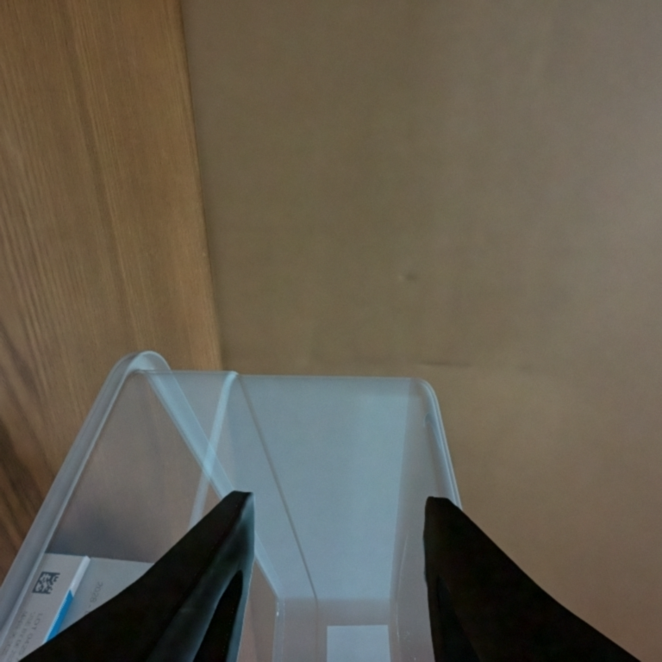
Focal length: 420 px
Point (271, 237) lies to the gripper's left.
With the gripper as reference, point (115, 349) sits to the left.
The planar move that aligns the end effector with point (463, 111) is 4.5 inches to the right and 5.1 inches up.
Measured along the approach axis, the fingertips are short of point (271, 237) by 14.7 inches.
Pointing the TCP at point (271, 237) means moving it in the image up.
